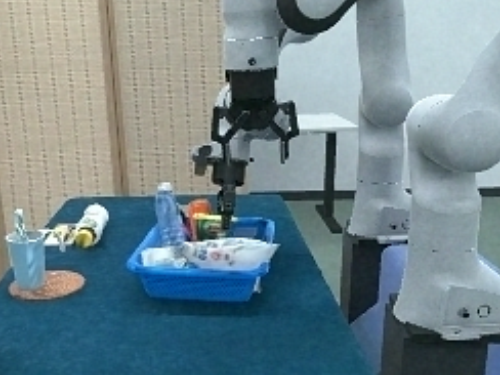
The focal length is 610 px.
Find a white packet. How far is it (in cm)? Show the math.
Pixel: (236, 248)
Edges: (178, 254), (274, 254)
Span in pixels = 274 - 178 = 96 px
True span ≈ 18.4 cm
Depth = focal length × true span / span in pixels = 610 × 18.4 / 96 = 116.9 cm
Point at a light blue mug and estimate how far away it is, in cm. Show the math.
Pixel: (25, 263)
Edges: (32, 231), (44, 284)
Span in pixels = √((44 - 32)² + (284 - 231)²) = 54 px
True span ≈ 11.6 cm
Depth = focal length × true span / span in pixels = 610 × 11.6 / 54 = 131.0 cm
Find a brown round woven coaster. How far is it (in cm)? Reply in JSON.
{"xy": [54, 289], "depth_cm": 126.7}
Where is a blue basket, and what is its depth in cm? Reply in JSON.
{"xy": [191, 289], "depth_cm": 119.0}
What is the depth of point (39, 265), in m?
1.260
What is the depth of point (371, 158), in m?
1.480
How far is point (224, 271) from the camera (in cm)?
113.8
